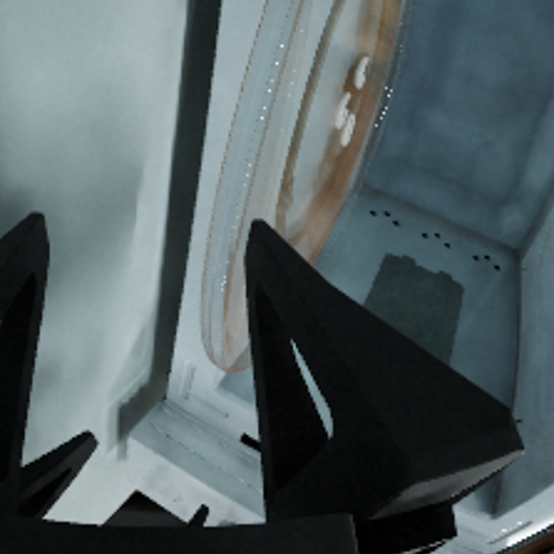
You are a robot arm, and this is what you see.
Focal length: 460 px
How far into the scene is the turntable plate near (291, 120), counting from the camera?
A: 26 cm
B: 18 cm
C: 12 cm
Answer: C
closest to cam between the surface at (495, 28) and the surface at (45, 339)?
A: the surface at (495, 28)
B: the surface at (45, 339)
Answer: B
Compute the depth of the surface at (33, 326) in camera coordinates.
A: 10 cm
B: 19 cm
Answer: A
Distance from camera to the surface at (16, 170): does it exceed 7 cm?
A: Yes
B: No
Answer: A
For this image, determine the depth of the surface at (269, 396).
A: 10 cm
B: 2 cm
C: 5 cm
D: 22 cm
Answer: A
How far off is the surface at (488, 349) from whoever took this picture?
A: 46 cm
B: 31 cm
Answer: B
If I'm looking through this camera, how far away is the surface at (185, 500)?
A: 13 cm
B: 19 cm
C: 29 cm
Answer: C
